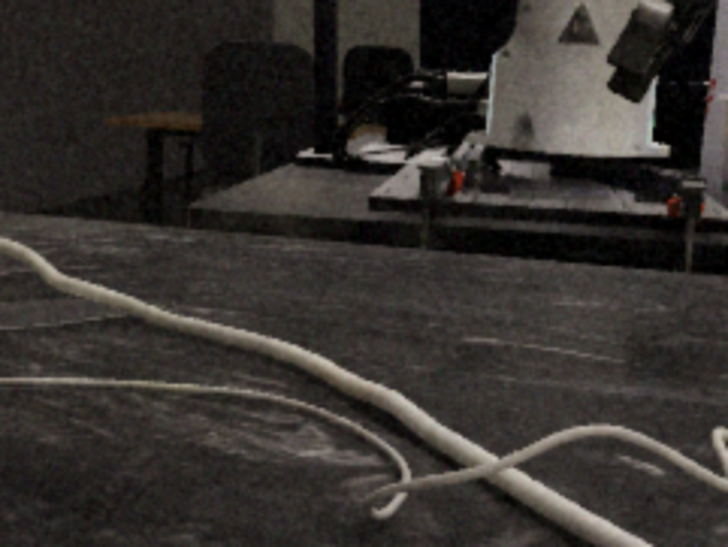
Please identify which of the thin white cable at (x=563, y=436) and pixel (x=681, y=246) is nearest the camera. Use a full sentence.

Between the thin white cable at (x=563, y=436) and pixel (x=681, y=246), the one that comes first in depth is the thin white cable at (x=563, y=436).

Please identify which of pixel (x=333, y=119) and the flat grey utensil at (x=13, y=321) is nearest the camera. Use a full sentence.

Between pixel (x=333, y=119) and the flat grey utensil at (x=13, y=321), the one that comes first in depth is the flat grey utensil at (x=13, y=321).

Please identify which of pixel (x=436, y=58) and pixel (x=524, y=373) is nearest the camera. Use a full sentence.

Between pixel (x=436, y=58) and pixel (x=524, y=373), the one that comes first in depth is pixel (x=524, y=373).

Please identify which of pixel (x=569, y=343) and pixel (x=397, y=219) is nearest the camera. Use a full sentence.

Between pixel (x=569, y=343) and pixel (x=397, y=219), the one that comes first in depth is pixel (x=569, y=343).

